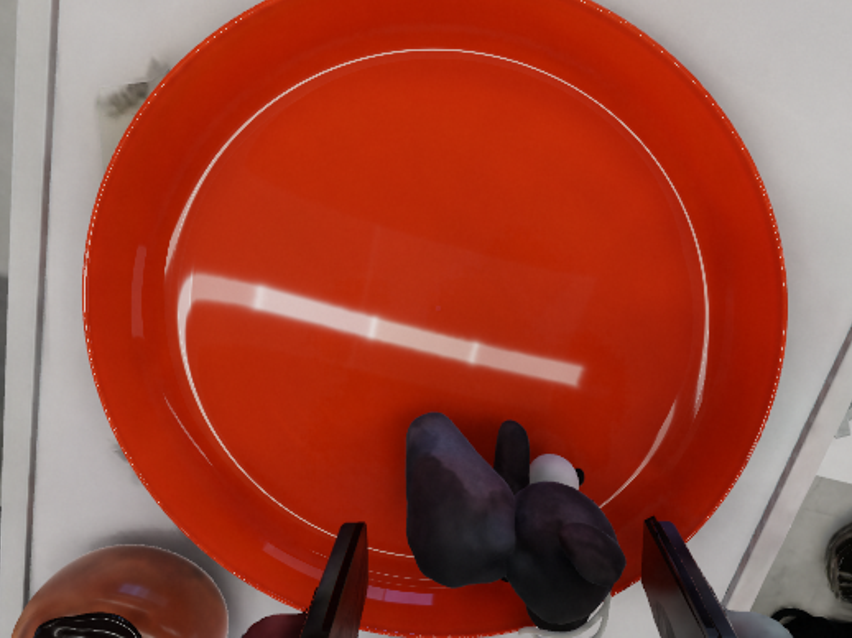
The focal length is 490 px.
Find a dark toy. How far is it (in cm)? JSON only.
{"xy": [540, 525], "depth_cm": 12.2}
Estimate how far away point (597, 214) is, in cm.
13.7
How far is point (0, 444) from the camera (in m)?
1.057
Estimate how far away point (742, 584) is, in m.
0.169
